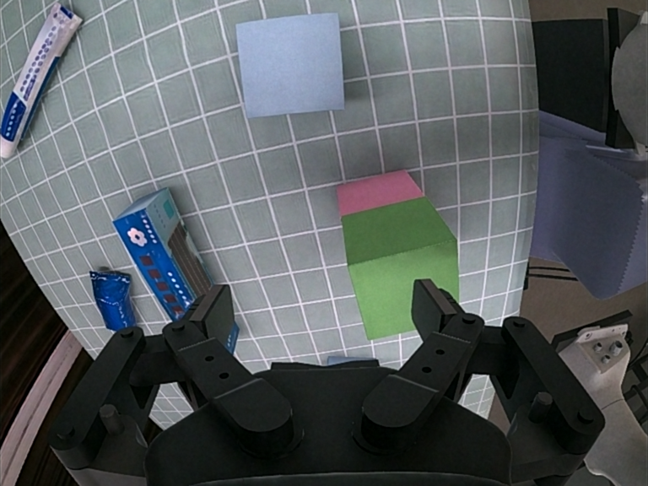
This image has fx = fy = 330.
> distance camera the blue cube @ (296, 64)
about 20 centimetres
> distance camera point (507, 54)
about 25 centimetres
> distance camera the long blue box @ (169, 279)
about 31 centimetres
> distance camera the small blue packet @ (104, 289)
about 36 centimetres
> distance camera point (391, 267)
about 20 centimetres
